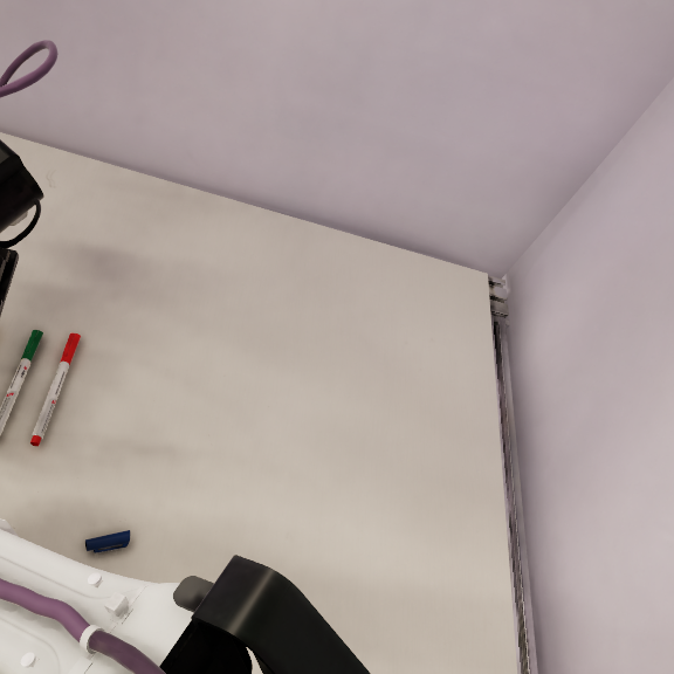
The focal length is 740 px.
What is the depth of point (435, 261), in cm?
106.0
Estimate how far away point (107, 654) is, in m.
0.23
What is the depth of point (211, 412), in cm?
81.4
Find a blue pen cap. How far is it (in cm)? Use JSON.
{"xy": [122, 538], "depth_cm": 69.3}
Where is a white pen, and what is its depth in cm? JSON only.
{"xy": [57, 385], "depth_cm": 77.4}
